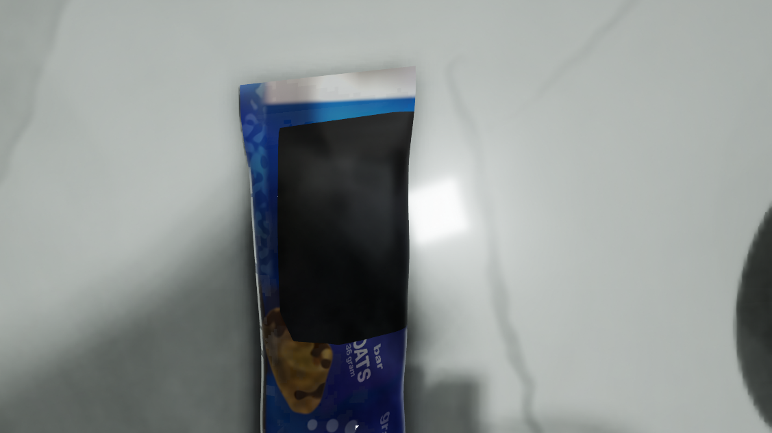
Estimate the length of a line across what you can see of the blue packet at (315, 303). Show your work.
True size ≈ 4.5 cm
Edges: (258, 306), (407, 299)
Apparent size = √((407 − 258)² + (306 − 299)²) = 149 px
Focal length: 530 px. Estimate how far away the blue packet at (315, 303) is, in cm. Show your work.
Depth = focal length × true size ÷ apparent size = 530 × 4.5 ÷ 149 = 16.0 cm
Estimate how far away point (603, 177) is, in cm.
16.0
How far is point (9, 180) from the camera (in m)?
0.160
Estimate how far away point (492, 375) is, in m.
0.172
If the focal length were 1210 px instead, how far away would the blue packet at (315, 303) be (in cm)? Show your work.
Depth = focal length × true size ÷ apparent size = 1210 × 4.5 ÷ 149 = 36.5 cm
